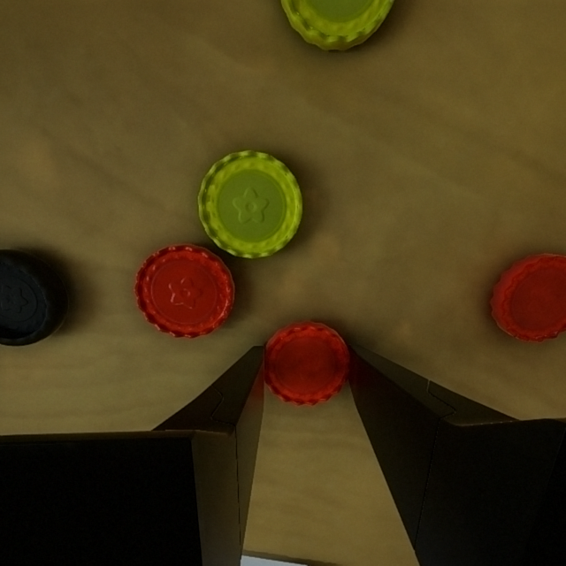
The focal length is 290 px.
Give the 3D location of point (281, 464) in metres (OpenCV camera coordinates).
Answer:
(-0.001, 0.077, 0.124)

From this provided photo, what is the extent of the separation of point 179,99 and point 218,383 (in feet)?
0.27

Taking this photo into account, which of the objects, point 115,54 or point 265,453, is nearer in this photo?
point 115,54

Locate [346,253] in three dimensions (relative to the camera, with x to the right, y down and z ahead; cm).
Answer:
(2.2, -1.0, 10.1)

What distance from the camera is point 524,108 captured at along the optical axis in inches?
3.58

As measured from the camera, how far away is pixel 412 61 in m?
0.09

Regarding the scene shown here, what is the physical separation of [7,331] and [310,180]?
0.11 meters

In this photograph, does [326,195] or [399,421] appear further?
[326,195]

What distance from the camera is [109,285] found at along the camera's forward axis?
0.10m

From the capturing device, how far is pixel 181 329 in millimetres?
100

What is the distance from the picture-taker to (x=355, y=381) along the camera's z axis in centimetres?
9.8

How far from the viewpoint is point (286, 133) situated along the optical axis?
3.54 inches

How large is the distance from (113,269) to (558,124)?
152 millimetres

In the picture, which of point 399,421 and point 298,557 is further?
point 298,557

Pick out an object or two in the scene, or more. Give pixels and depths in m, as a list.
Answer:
- yellow disc (264, 197): 0.090 m
- red disc (312, 367): 0.105 m

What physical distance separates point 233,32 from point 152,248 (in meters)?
0.07

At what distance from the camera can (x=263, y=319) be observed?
106 mm

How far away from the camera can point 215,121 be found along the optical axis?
0.09m
